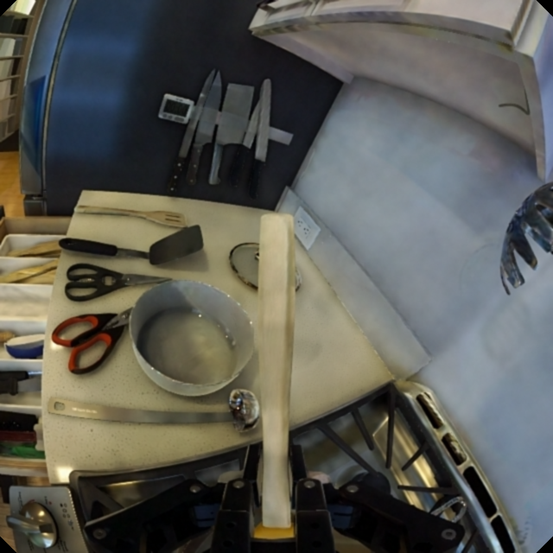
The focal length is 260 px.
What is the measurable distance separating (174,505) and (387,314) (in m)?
0.542

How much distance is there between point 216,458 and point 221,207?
674mm

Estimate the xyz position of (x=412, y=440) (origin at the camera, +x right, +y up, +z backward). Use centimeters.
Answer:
(25.7, -30.9, -37.9)

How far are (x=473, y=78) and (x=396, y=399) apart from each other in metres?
0.539

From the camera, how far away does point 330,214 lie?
0.702 meters

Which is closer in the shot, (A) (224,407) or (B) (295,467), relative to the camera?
(B) (295,467)

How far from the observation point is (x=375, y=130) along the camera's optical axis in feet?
1.831

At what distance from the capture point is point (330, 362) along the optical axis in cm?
47.8

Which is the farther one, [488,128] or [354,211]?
[354,211]

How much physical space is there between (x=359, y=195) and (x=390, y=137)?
0.169 meters

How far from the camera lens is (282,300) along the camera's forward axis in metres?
0.132

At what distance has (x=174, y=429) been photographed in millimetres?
277

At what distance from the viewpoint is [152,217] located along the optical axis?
0.568 m

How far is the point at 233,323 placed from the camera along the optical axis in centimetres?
41.1

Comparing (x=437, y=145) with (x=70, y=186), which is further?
(x=70, y=186)

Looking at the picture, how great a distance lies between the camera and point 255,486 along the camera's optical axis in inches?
3.70

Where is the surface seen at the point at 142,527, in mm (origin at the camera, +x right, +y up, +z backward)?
(-47, -88, -52)
